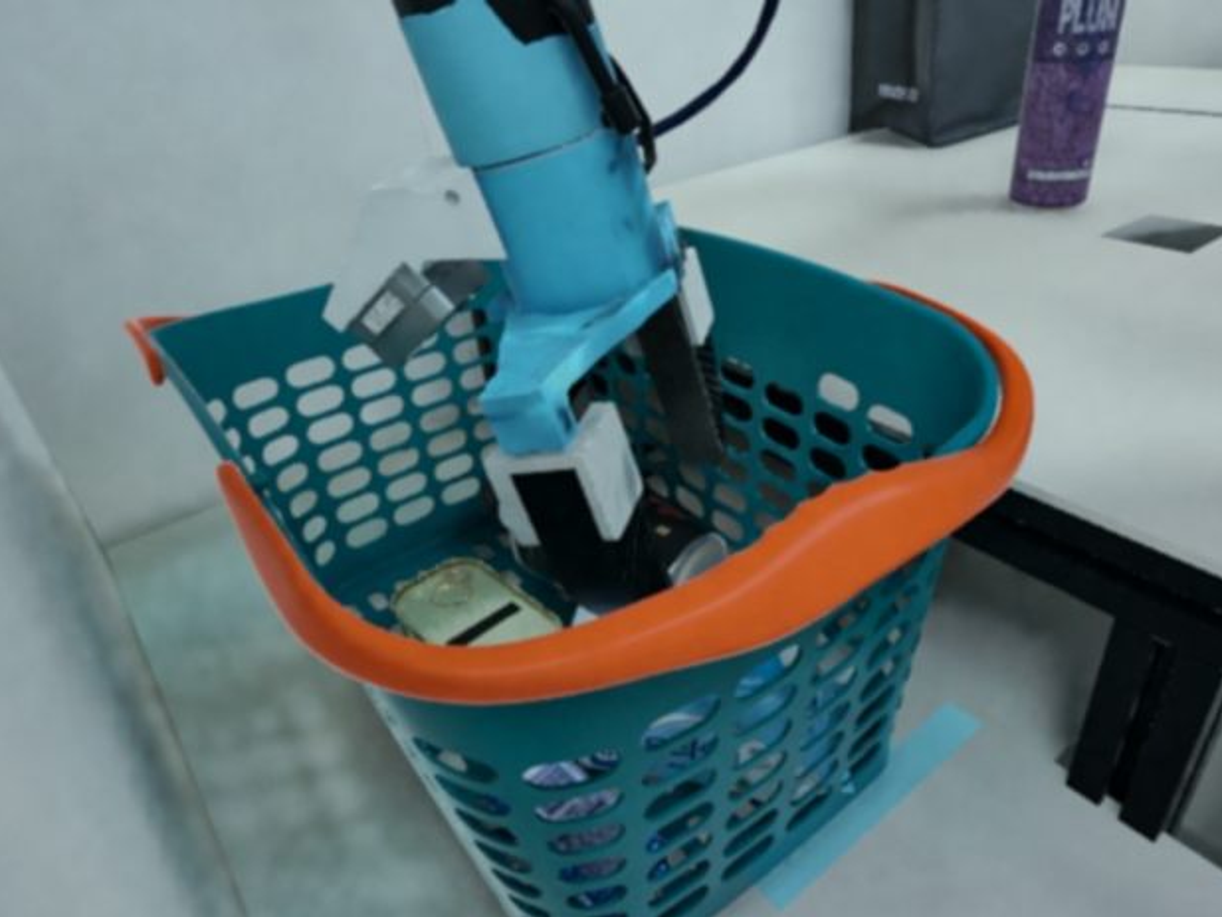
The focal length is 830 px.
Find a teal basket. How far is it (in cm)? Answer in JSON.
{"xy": [704, 632], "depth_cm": 19.9}
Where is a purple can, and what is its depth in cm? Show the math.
Pixel: (1054, 117)
Endpoints: (1024, 96), (1104, 109)
Apparent size = sqrt((1104 - 1024)^2 + (109 - 96)^2) = 81 px
Physical size: about 5.6 cm
Distance from the camera = focal length * physical size / apparent size = 830 * 5.6 / 81 = 57.4 cm
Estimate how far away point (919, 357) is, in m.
0.34
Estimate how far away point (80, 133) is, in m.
0.50
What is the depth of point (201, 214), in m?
0.55
